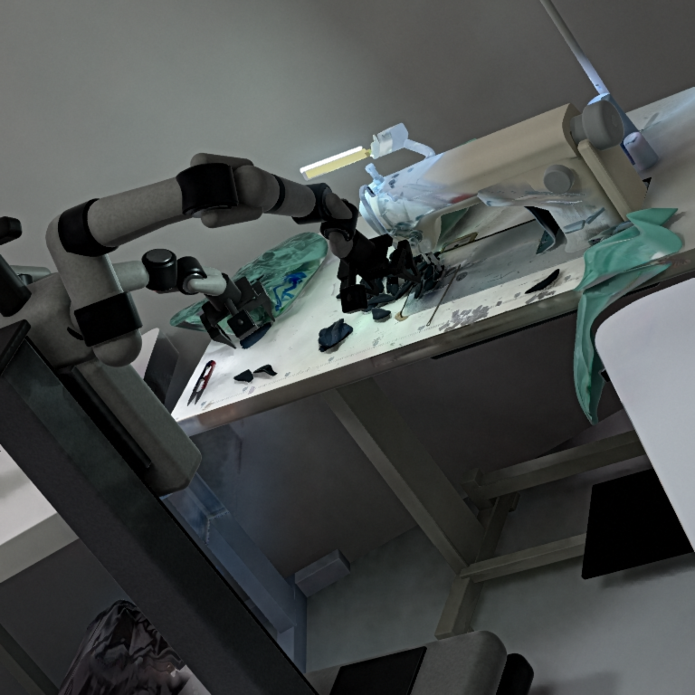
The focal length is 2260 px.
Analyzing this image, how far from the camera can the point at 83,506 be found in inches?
143.64

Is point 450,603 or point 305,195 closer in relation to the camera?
point 305,195

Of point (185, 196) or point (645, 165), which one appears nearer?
point (185, 196)

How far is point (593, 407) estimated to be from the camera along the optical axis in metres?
3.757

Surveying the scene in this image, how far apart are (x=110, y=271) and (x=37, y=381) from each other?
20.8cm

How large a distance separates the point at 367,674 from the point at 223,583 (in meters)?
0.498

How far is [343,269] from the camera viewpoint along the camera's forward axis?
383.3cm

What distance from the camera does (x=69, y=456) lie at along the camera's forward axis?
11.773 ft

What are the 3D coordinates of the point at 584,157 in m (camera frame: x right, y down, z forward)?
(0.389, -0.314, 3.727)

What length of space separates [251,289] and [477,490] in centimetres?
76.0

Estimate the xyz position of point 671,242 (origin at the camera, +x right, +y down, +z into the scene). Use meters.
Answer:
(0.520, -0.168, 3.638)

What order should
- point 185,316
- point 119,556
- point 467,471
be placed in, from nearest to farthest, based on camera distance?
point 119,556 < point 185,316 < point 467,471

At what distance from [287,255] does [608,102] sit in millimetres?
880

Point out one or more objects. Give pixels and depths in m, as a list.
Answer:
- green plastic bag (602, 283): 3.693 m

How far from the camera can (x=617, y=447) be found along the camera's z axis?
14.744ft

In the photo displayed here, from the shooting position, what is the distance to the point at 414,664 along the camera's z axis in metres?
4.129

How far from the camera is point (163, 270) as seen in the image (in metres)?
4.105

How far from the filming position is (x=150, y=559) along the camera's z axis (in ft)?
12.087
